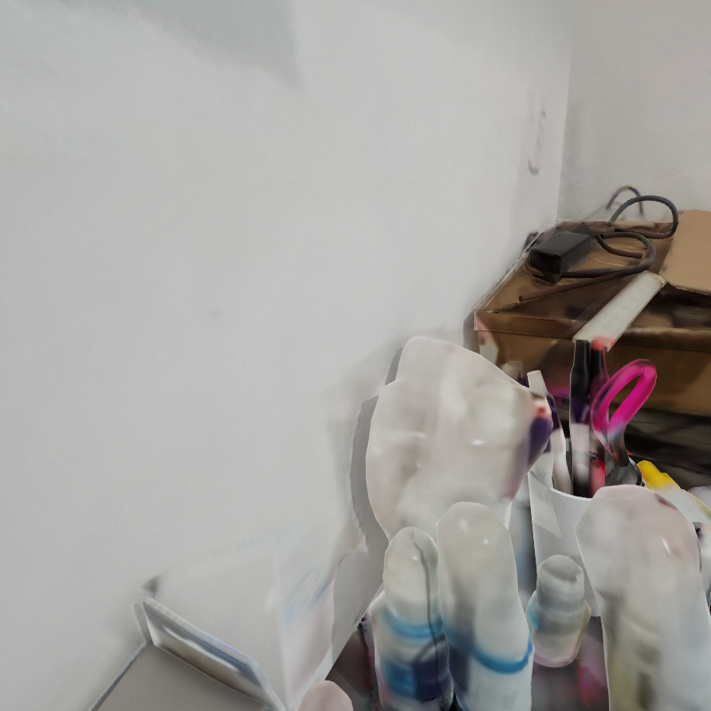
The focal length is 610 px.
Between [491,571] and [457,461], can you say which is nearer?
[491,571]

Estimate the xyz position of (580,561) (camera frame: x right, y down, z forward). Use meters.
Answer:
(0.135, 0.124, 0.366)

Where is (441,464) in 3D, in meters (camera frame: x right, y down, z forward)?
(0.043, 0.054, 0.305)

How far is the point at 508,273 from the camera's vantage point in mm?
587

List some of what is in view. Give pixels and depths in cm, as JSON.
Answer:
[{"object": "white bottle", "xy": [483, 553], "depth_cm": 25.8}, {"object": "ruler", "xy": [611, 328], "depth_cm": 43.2}, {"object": "grey bottle", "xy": [560, 605], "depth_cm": 30.1}, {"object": "tall whitish bottle", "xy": [633, 564], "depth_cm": 25.9}]

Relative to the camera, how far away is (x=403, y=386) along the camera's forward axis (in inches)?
12.54

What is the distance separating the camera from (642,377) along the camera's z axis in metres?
0.360

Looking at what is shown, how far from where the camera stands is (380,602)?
30.7 cm

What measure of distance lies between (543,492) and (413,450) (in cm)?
10.4

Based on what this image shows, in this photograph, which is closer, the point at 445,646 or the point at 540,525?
the point at 445,646

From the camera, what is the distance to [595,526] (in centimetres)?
27.3

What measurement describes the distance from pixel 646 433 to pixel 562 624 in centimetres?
26.8

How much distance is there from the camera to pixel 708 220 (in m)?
0.697

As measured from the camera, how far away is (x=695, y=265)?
0.548m

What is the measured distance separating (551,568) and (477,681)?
0.210 ft

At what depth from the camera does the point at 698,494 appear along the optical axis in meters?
0.407
